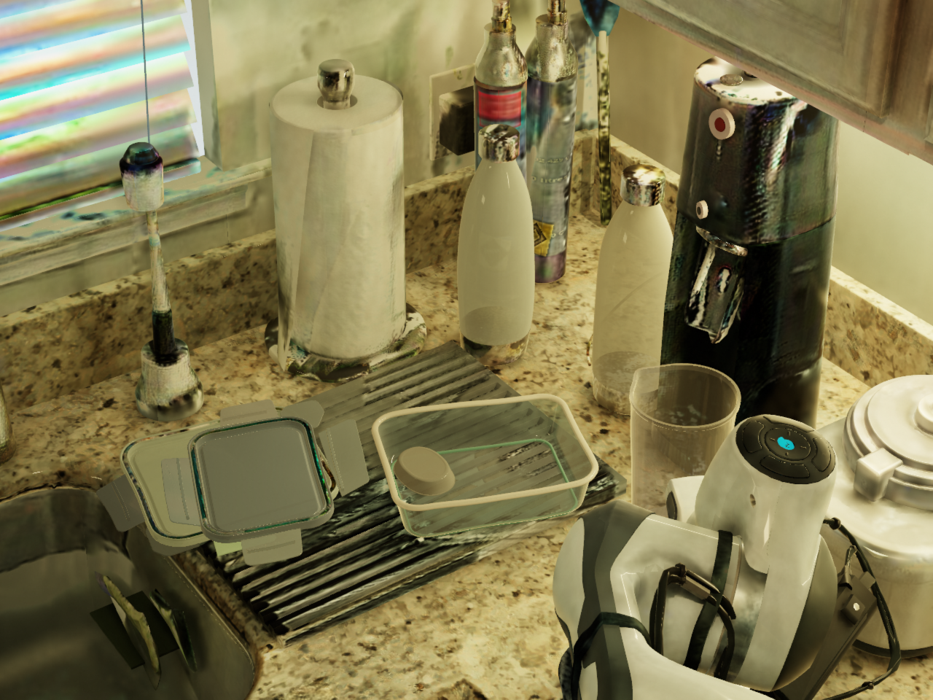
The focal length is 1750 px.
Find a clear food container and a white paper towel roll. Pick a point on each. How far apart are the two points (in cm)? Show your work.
Clear food container: at (472, 434), depth: about 181.2 cm
White paper towel roll: at (355, 237), depth: about 187.1 cm
Gap in the image plane: about 24.3 cm
Depth gap = 187.1 - 181.2 = 5.9 cm
Distance = sqrt(gap in the image plane^2 + depth gap^2) = sqrt(24.3^2 + 5.9^2) = 25.0 cm
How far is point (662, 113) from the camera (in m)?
2.13
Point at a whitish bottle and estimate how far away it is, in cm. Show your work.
Pixel: (488, 234)
Opposite edges: (458, 245), (534, 245)
Size in pixels = 534 - 458 = 76 px
True size: about 8.2 cm
Depth = focal length * true size / size in pixels = 1750 * 8.2 / 76 = 188.8 cm
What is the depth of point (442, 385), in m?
1.92
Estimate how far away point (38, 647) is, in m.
1.90
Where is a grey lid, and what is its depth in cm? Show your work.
Pixel: (263, 480)
Opposite edges: (164, 492), (325, 475)
Size in pixels = sqrt((325 - 164)^2 + (492 - 475)^2) = 162 px
True size: about 15.9 cm
Depth = focal length * true size / size in pixels = 1750 * 15.9 / 162 = 171.8 cm
